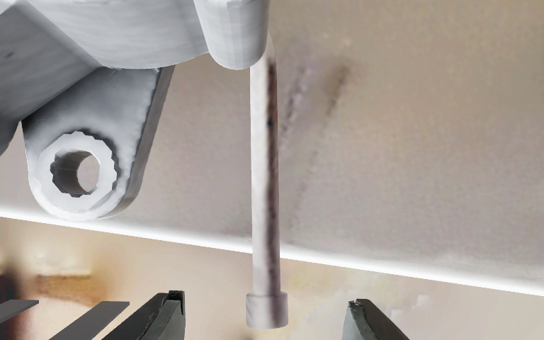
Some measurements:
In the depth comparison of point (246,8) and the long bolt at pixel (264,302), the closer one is point (246,8).
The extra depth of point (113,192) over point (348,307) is 52 mm.
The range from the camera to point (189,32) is 118 mm.
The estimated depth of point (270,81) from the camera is 181 mm.
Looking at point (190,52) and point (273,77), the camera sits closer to point (190,52).
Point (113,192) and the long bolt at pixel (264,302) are 66 mm apart.
